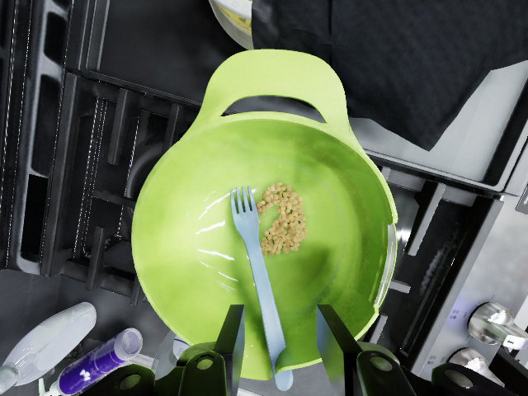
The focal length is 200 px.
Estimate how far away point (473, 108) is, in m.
0.20
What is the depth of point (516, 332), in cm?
23.3
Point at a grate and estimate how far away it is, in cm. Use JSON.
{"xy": [82, 95], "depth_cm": 22.7}
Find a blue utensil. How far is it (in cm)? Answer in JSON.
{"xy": [272, 332], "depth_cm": 17.1}
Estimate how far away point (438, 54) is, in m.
0.13
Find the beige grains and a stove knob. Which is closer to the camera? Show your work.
Beige grains: at (272, 198), depth ≈ 21.2 cm
Stove knob: at (486, 327), depth ≈ 24.1 cm
Compare the depths: 21.2 < 24.1
Answer: beige grains
